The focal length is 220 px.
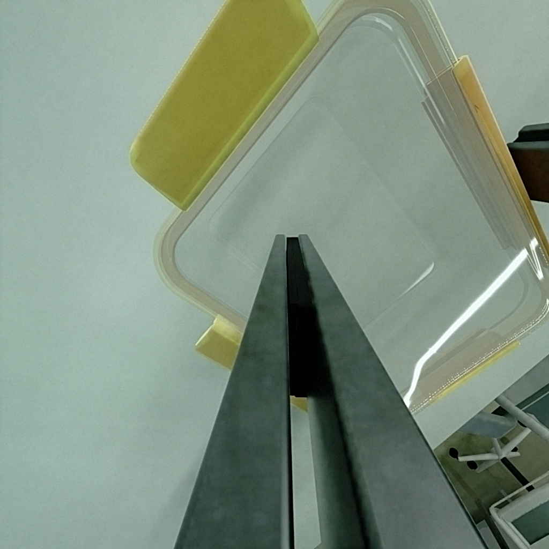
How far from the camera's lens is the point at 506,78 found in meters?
0.145

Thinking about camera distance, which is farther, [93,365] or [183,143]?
[93,365]

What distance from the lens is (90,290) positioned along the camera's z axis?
6.62 inches

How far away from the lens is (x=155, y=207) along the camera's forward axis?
0.493 ft

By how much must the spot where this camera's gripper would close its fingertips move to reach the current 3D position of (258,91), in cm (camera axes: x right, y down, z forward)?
(-1.2, -5.1, -3.1)

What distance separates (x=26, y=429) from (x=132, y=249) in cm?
22.7

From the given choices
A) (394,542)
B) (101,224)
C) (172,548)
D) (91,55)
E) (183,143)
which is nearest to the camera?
(394,542)

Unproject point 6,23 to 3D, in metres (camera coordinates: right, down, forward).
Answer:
(-0.132, -0.124, 0.109)

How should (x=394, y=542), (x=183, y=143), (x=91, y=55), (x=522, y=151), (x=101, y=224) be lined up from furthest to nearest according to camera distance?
1. (x=101, y=224)
2. (x=91, y=55)
3. (x=522, y=151)
4. (x=183, y=143)
5. (x=394, y=542)

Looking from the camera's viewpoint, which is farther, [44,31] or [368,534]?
[44,31]

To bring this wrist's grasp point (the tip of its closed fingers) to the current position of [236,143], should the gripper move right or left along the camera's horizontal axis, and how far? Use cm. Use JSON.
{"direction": "left", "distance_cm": 2.0}

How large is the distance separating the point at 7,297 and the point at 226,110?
217mm

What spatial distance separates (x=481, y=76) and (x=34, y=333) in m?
0.371

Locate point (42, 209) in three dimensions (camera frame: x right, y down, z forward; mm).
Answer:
(-150, -42, 143)

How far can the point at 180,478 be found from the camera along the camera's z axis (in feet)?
0.921

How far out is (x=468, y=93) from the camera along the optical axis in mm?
79

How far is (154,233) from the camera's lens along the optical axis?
15.7cm

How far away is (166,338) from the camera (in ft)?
0.635

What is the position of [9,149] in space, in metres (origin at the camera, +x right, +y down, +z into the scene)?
(-0.154, -0.073, 0.129)

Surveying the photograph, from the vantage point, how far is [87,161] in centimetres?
13.5

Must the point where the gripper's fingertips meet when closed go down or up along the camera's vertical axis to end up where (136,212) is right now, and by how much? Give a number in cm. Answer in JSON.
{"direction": "up", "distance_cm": 3.9}

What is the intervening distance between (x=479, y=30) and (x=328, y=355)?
0.220 meters

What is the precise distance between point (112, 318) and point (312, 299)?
196 millimetres

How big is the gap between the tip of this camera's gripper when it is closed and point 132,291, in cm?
14.1

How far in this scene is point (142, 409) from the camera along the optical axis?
0.225 metres

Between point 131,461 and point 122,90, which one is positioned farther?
point 131,461
